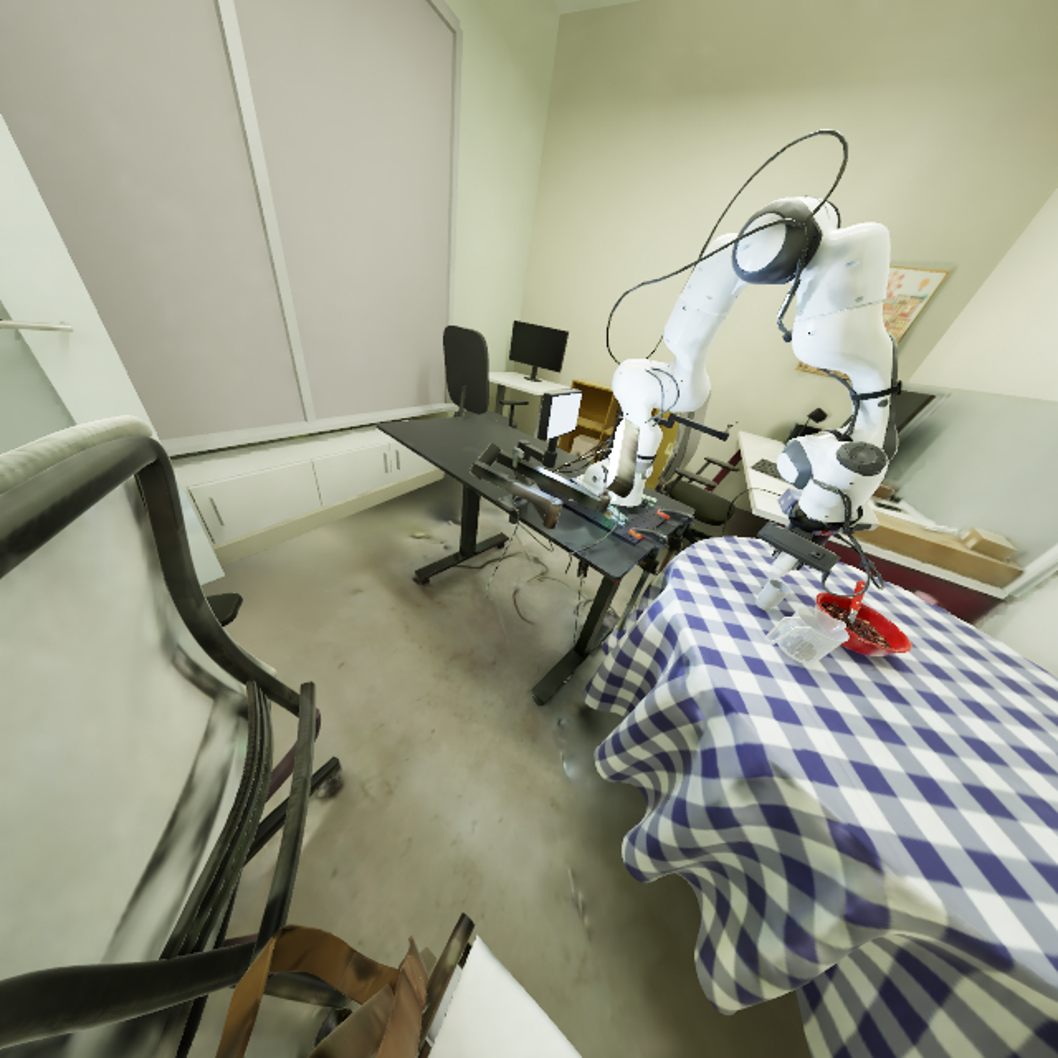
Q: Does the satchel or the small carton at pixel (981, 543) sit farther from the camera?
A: the small carton
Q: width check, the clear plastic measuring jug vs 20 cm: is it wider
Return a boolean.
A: false
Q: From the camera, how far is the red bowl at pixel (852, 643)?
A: ~63.7 cm
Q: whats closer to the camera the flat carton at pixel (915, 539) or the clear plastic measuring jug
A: the clear plastic measuring jug
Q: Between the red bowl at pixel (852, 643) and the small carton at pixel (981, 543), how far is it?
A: ~100.2 cm
